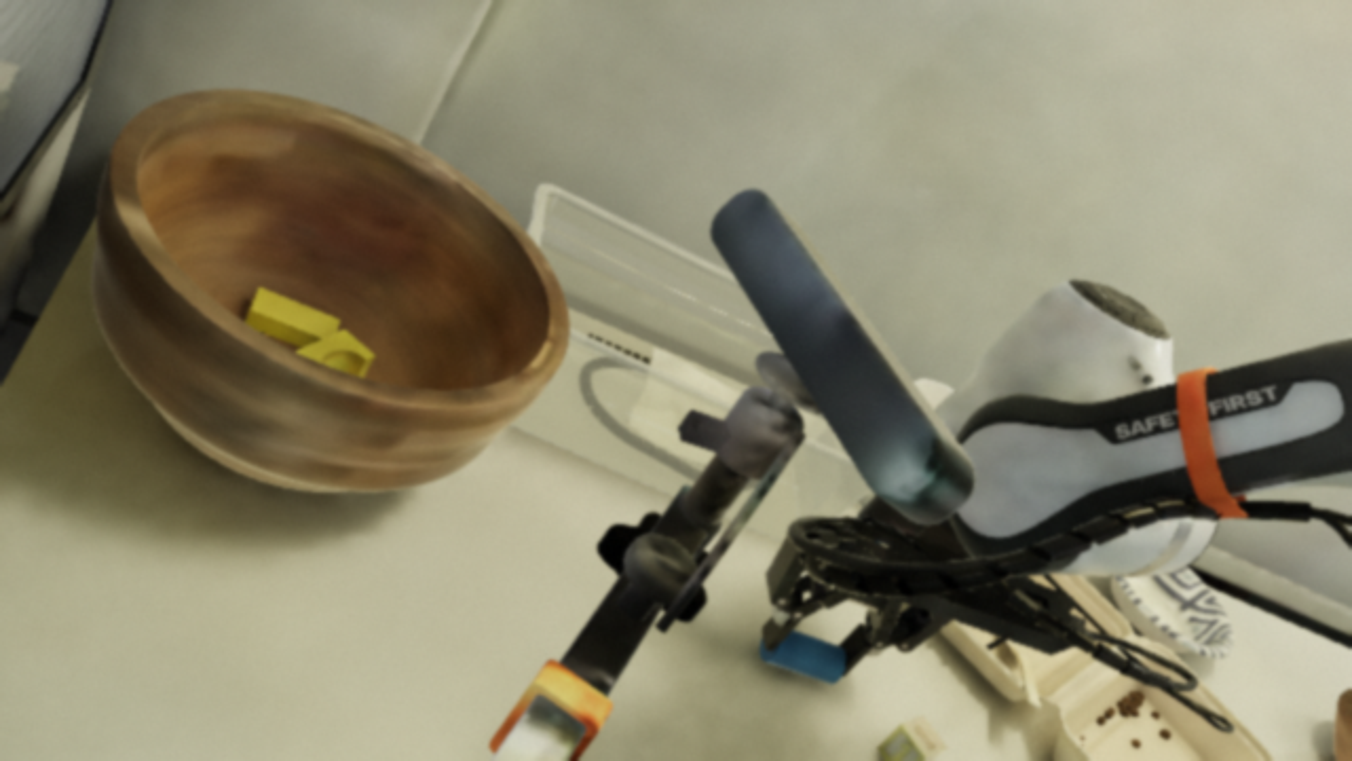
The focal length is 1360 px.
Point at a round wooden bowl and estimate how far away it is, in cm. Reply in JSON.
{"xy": [497, 339], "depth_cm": 95.5}
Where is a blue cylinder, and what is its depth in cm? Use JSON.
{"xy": [801, 660], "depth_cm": 98.8}
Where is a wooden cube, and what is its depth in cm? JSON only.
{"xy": [905, 745], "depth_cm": 97.5}
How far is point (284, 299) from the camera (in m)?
0.95
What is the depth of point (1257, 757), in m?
1.19
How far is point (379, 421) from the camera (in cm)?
76.4
